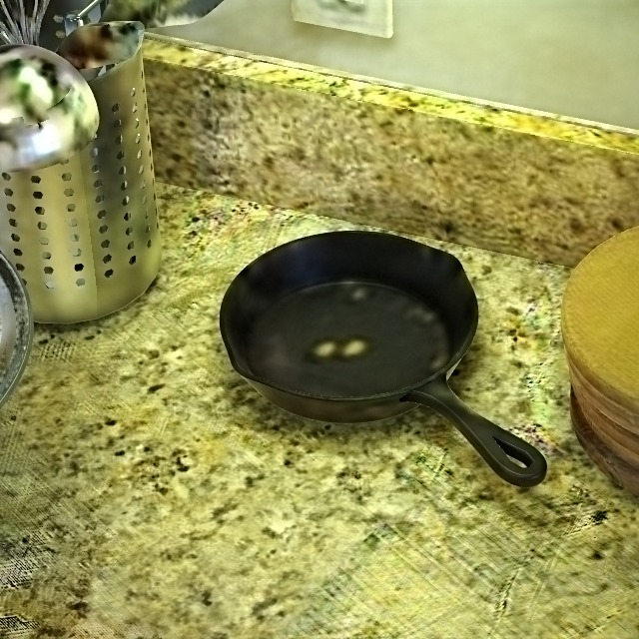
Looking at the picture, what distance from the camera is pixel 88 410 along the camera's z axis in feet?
4.96

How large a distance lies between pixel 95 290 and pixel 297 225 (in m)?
0.16

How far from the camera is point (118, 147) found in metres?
1.50

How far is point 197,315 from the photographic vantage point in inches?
62.02

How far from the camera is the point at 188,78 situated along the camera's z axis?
5.289ft

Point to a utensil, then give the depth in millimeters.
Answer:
[109,50], 1434 millimeters

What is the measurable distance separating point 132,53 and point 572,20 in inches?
10.67

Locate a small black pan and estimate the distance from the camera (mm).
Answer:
[350, 361], 1529 mm

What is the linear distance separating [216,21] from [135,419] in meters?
0.28

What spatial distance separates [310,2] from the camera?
1565 mm

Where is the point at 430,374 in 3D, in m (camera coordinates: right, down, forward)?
(0.067, 0.034, 1.517)

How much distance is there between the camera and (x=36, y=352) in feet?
5.10

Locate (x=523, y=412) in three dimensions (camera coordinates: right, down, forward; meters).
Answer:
(0.122, 0.056, 1.496)

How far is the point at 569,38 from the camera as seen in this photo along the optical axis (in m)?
1.52

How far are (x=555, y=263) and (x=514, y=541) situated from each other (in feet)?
0.81

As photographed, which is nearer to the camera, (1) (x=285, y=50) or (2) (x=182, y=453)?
(2) (x=182, y=453)

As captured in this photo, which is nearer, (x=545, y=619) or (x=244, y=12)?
(x=545, y=619)

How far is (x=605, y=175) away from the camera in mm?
1539

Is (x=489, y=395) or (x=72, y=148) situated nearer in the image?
(x=72, y=148)

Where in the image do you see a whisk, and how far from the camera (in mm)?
(33, 40), 1492 mm
